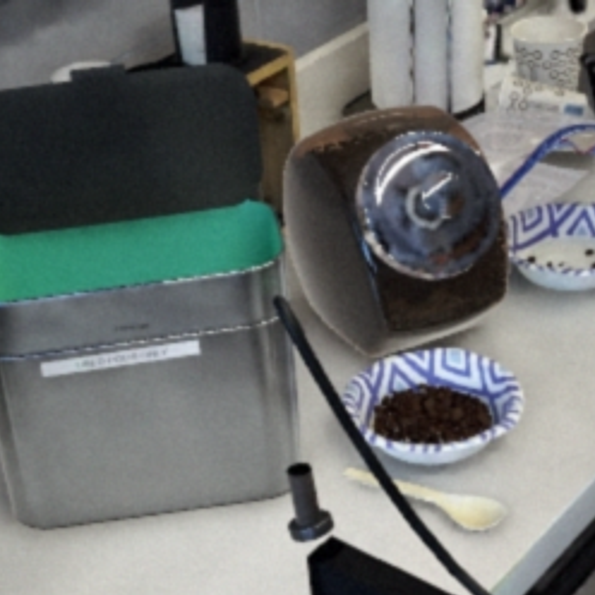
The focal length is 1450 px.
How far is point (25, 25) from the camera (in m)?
1.376
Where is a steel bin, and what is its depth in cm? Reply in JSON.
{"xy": [125, 356], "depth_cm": 109.4}
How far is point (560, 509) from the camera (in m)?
1.137
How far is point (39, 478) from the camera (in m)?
1.149
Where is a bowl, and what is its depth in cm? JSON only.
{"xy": [581, 233], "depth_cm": 148.1}
